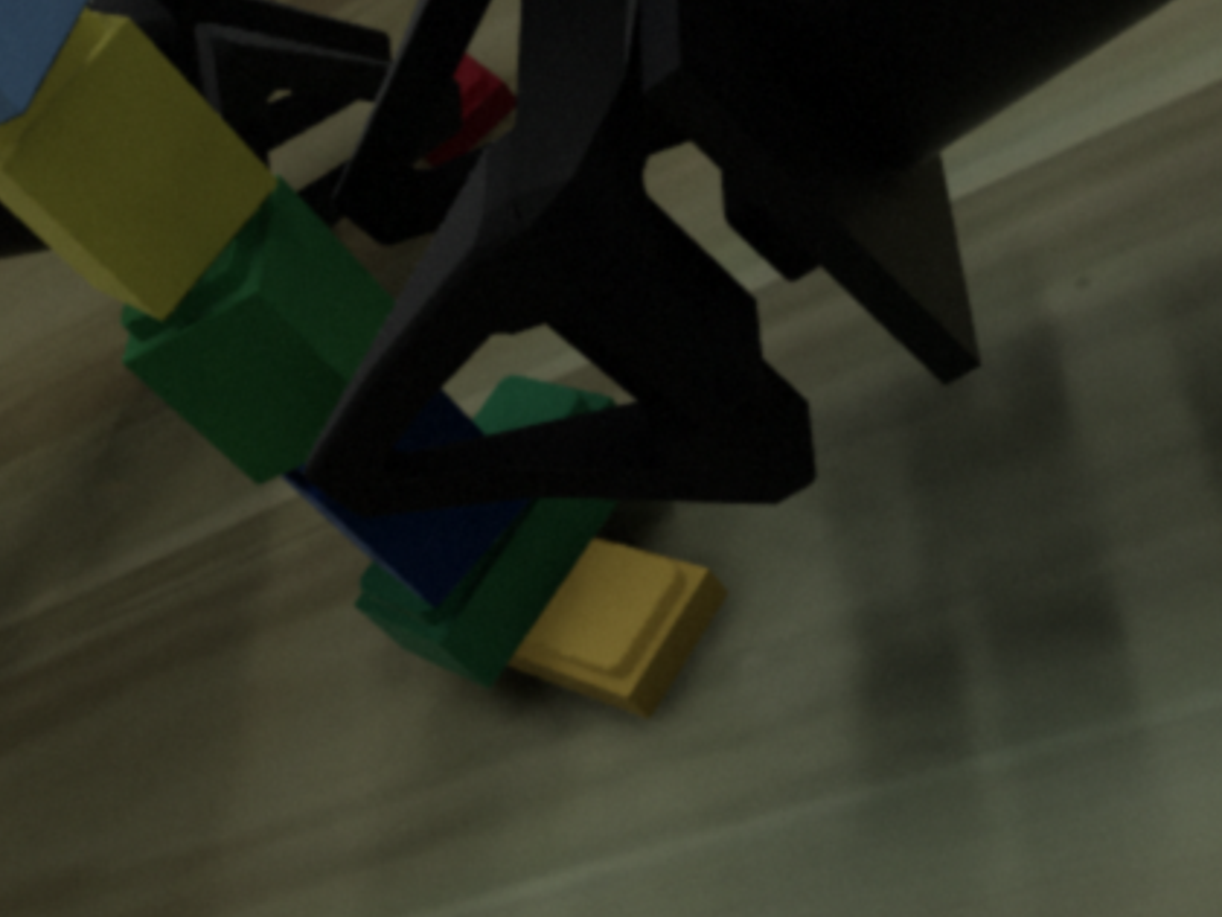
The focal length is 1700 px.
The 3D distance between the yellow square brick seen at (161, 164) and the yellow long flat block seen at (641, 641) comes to 133 millimeters.
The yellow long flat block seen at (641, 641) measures 31 millimeters across.
